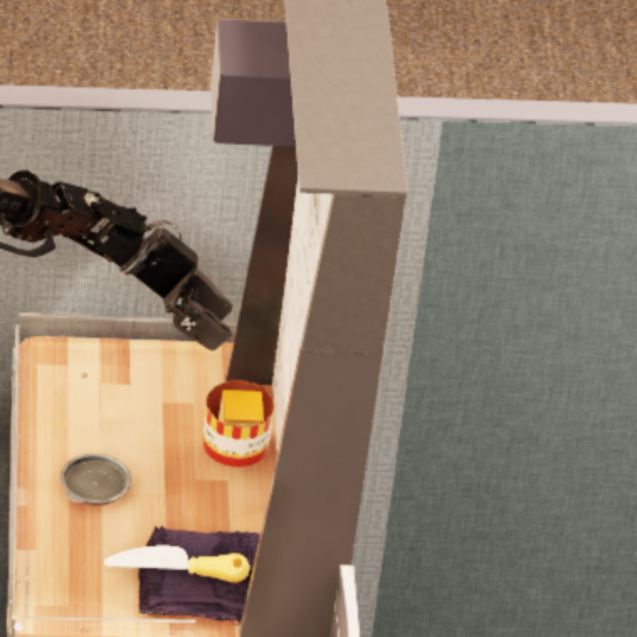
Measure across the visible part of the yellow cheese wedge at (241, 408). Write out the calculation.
Physical size ≈ 3.8 cm
Edges: (220, 408), (261, 408)
Size in the image = 261 - 220 = 41 px
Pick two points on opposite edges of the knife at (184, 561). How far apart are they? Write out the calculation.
Physical size ≈ 11.9 cm
Edges: (117, 553), (248, 569)
Size in the image = sqrt((248 - 117)^2 + (569 - 553)^2) = 132 px
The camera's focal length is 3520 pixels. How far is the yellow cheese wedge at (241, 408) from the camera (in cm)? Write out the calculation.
Distance from the camera = focal length * physical size / size in the image = 3520 * 3.8 / 41 = 326.2 cm
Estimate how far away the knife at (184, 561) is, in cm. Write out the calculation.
Distance from the camera = focal length * physical size / size in the image = 3520 * 11.9 / 132 = 317.3 cm
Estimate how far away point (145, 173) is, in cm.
334.4
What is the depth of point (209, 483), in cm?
329.1
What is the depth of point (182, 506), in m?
3.263
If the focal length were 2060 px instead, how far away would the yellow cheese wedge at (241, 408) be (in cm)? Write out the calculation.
Distance from the camera = focal length * physical size / size in the image = 2060 * 3.8 / 41 = 190.9 cm
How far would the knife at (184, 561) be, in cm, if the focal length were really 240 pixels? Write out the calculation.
Distance from the camera = focal length * physical size / size in the image = 240 * 11.9 / 132 = 21.6 cm
